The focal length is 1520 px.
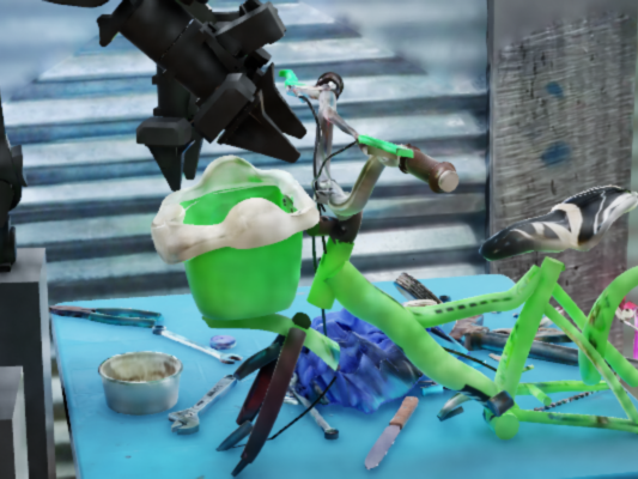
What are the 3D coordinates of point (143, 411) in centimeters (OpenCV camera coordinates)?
(-22.8, 22.2, 197.7)

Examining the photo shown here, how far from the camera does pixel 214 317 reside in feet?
5.71

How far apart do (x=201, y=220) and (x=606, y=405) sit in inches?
23.94

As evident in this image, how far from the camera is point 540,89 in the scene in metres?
2.71

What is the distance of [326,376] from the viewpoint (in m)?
2.01

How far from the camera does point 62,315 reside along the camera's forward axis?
233.0 cm

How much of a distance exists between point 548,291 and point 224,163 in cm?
43.0

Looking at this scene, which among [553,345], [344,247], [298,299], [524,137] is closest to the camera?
[344,247]

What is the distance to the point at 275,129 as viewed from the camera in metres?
1.40

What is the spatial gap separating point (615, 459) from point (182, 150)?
65.9 cm

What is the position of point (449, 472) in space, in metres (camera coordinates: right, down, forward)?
(0.157, 0.280, 1.830)

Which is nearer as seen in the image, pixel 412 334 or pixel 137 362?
pixel 412 334

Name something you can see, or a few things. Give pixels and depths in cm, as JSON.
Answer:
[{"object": "knife", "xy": [393, 428], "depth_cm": 193.2}, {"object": "green handled pliers", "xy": [137, 316], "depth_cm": 232.3}, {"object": "adjustable wrench", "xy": [190, 425], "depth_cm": 192.5}]

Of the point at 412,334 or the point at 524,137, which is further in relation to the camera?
the point at 524,137

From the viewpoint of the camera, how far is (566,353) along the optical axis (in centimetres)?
215.7

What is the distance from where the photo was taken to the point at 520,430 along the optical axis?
1.95m

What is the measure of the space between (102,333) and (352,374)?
445mm

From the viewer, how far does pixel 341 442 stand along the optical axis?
6.263 ft
